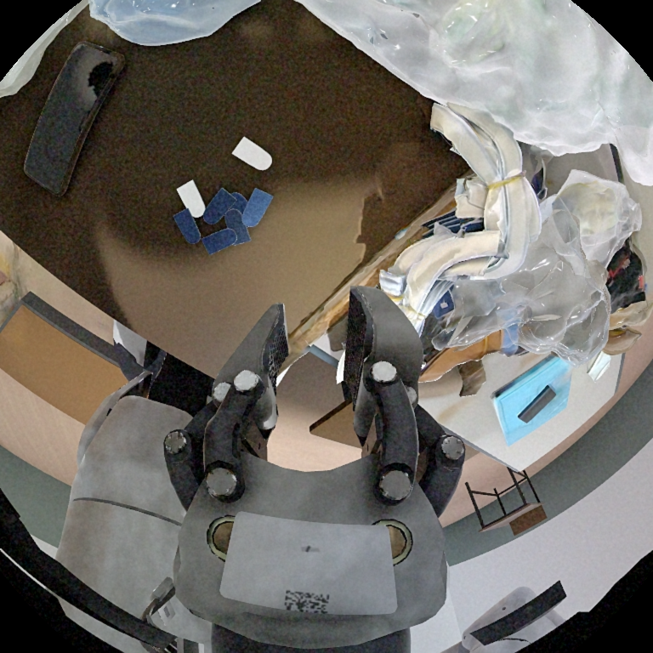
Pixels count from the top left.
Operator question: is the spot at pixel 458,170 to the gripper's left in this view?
no
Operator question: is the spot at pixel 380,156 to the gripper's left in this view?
no
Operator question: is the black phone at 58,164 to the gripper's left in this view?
yes
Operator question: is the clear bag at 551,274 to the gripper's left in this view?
no
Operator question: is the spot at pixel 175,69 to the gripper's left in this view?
yes
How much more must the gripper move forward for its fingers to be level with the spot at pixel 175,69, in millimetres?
181
